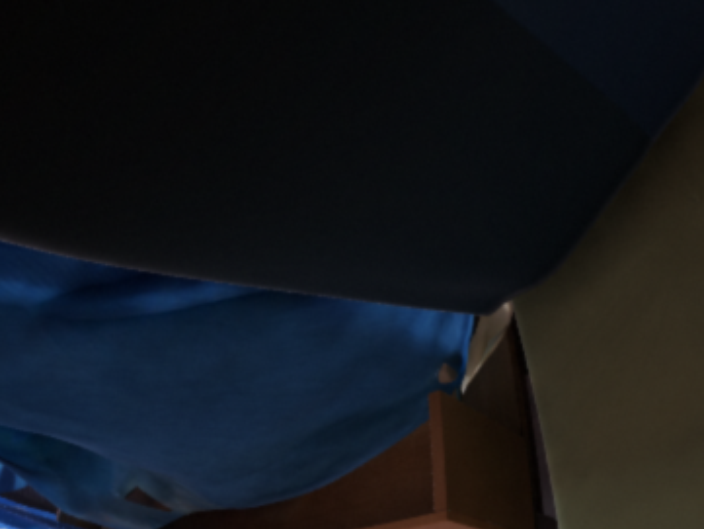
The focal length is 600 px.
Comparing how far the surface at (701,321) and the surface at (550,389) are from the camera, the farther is the surface at (550,389).
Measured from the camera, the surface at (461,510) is 38.4 cm away.
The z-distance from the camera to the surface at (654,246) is 31.2 cm.
